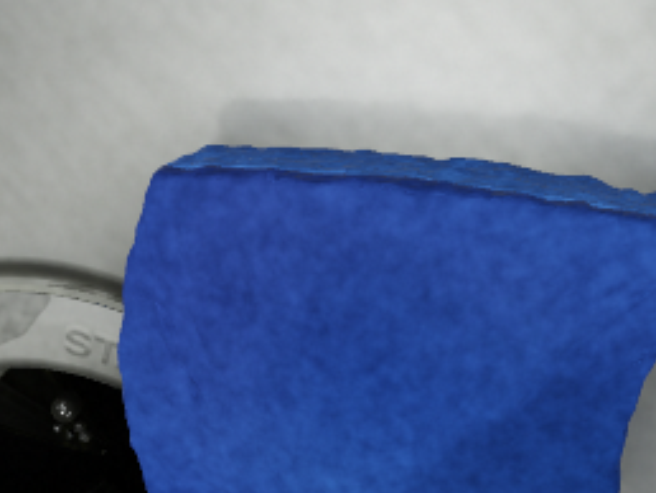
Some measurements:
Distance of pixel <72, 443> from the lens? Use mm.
192 millimetres.
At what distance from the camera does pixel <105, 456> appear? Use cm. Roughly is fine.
20 centimetres.
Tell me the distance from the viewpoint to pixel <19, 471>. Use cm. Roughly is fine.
20 centimetres.
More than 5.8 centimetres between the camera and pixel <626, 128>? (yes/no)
Yes.
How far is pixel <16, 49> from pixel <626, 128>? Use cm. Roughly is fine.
9 centimetres.
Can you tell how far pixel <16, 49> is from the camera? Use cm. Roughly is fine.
12 centimetres.
